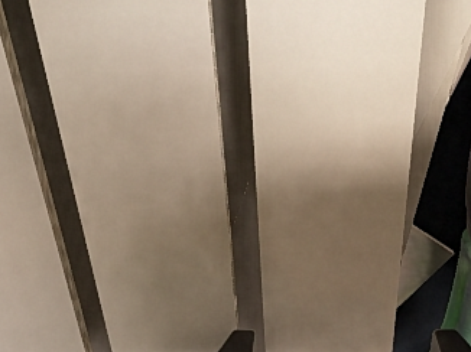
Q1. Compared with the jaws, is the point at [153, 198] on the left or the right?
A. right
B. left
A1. B

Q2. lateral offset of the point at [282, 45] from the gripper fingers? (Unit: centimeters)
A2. left 1.1 centimeters

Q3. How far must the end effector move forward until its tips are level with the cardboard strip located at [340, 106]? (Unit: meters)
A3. 0.008 meters

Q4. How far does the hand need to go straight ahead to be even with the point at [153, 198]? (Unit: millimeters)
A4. 9 millimeters

